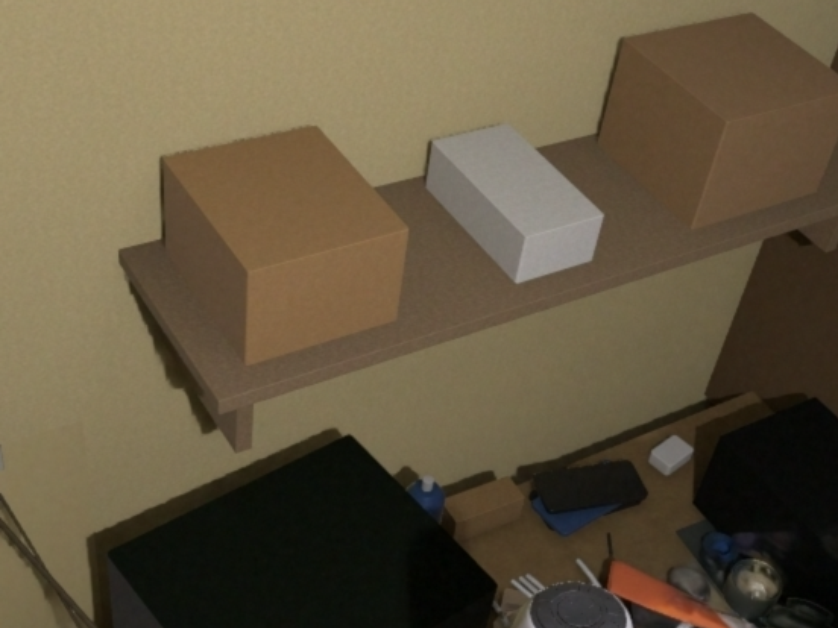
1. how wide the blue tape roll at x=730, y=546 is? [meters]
0.05 metres
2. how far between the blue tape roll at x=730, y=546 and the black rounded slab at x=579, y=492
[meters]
0.22 metres
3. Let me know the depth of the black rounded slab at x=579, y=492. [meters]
1.75 metres
